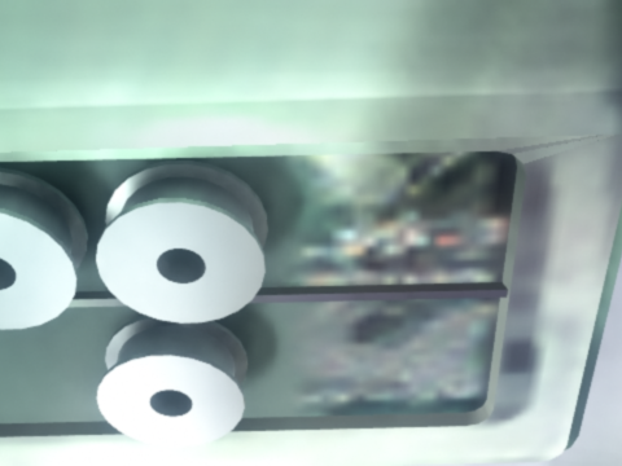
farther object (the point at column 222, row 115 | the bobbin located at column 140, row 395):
The bobbin located at column 140, row 395
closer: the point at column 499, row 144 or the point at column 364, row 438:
The point at column 499, row 144
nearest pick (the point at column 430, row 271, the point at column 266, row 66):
The point at column 266, row 66
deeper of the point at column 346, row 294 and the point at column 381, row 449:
The point at column 381, row 449
